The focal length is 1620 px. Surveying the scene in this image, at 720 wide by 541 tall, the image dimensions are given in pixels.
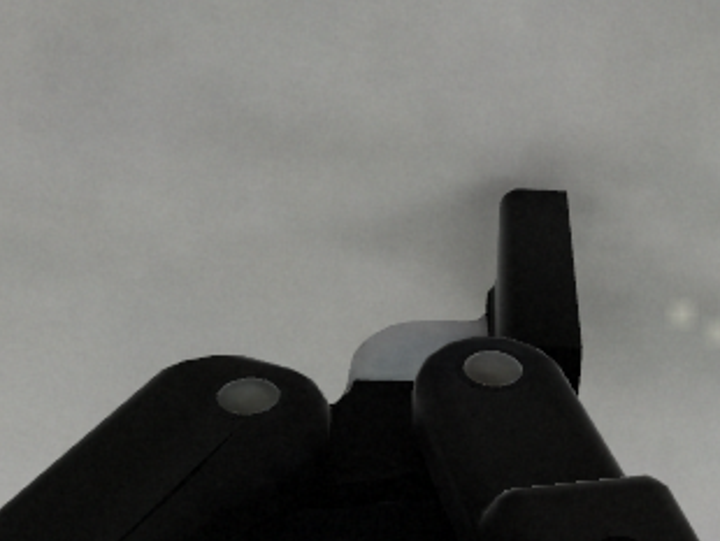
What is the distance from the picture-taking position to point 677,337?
0.593 ft

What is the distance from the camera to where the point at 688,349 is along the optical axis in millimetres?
182

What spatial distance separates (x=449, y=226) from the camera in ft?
0.565

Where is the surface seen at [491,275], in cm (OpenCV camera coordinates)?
(1.4, 0.1, 17.7)

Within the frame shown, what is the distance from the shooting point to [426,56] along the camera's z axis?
157 mm

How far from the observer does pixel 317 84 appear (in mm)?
160

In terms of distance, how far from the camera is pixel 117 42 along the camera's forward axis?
15.6cm

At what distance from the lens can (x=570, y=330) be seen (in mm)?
137

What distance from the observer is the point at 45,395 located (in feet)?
0.632

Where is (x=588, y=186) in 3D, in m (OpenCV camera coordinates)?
(0.024, -0.009, 0.167)

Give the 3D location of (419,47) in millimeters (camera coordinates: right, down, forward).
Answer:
(6, -21, 156)

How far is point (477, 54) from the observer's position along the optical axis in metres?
0.156
